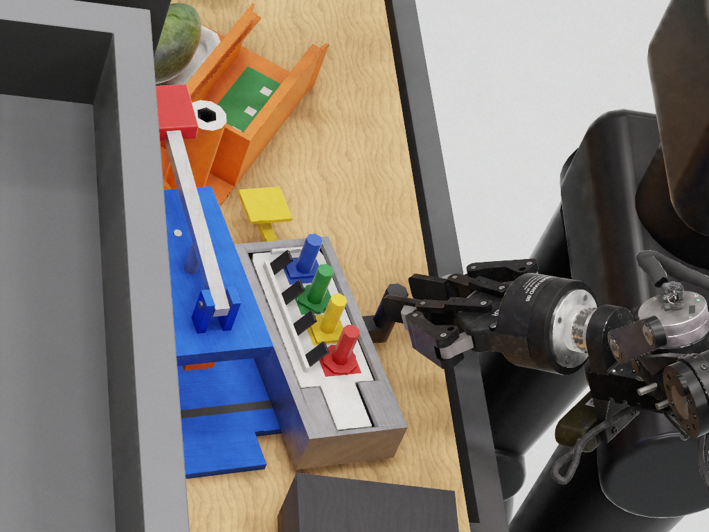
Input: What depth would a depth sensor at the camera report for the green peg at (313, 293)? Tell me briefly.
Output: Somewhere near 205cm.
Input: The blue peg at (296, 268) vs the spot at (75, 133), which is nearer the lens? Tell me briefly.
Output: The spot at (75, 133) sits closer.
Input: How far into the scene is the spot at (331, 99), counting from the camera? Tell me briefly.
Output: Roughly 230cm.
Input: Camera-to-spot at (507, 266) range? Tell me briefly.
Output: The camera is 205cm from the spot at (507, 266).
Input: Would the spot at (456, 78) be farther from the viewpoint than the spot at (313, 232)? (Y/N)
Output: Y
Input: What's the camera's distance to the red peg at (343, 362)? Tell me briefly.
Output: The camera is 202cm from the red peg at (343, 362).
